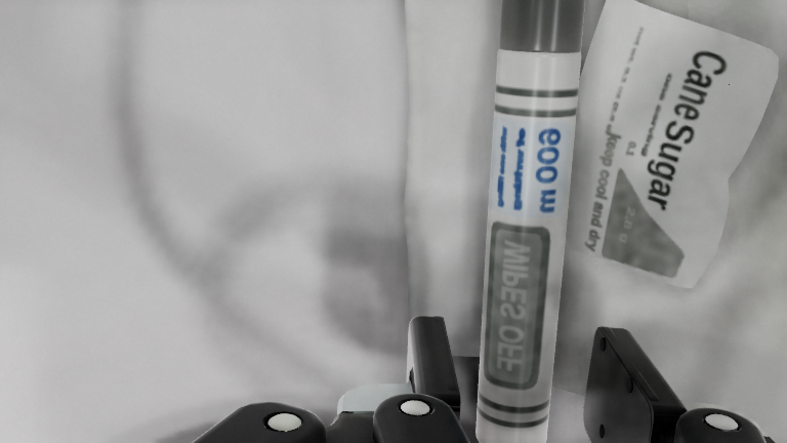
Need to align with pixel x=427, y=78: what's my horizontal and vertical correction, in millimetres? Just the number. Count right and up as positive.
[-17, 56]
Need to align with pixel x=264, y=282: what's my horizontal and vertical correction, in millimetres? Just the number. Positive means right and up.
[-52, 12]
Need to align with pixel x=646, y=98: what's my horizontal and vertical correction, in millimetres? Just the number. Count right and up as positive.
[24, 53]
